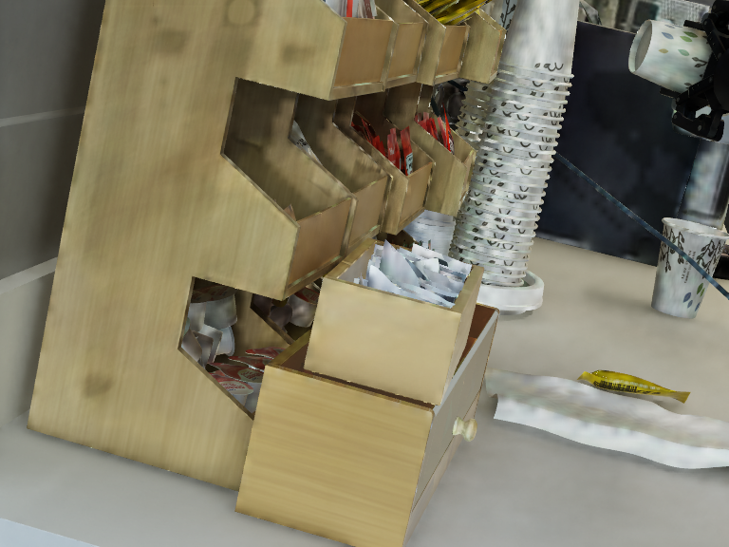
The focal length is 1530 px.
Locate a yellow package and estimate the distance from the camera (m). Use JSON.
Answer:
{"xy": [630, 386], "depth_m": 1.477}

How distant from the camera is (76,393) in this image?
1.01 metres

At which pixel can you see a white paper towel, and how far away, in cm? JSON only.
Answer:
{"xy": [680, 445], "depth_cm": 127.1}

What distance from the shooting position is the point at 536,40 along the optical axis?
1655mm

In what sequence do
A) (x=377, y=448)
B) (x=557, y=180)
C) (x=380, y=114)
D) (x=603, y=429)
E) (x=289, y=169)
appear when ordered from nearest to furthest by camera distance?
(x=377, y=448)
(x=289, y=169)
(x=603, y=429)
(x=380, y=114)
(x=557, y=180)

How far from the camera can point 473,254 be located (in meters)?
1.71

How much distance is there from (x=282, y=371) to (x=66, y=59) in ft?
0.84

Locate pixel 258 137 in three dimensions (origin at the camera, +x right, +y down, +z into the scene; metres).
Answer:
(-0.078, -0.100, 1.119)

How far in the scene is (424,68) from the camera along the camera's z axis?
1.27 metres

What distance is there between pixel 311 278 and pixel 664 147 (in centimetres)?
133.6

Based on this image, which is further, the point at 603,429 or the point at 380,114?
the point at 380,114

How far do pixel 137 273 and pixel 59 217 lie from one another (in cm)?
11.2

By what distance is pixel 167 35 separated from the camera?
96.0 centimetres

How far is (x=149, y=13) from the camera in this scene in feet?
3.15

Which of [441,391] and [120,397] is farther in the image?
[120,397]

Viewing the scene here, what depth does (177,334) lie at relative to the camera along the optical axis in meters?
0.99

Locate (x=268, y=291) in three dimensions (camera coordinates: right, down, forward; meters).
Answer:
(-0.061, 0.011, 0.971)

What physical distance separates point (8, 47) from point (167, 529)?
30.3cm

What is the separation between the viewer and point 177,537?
906 mm
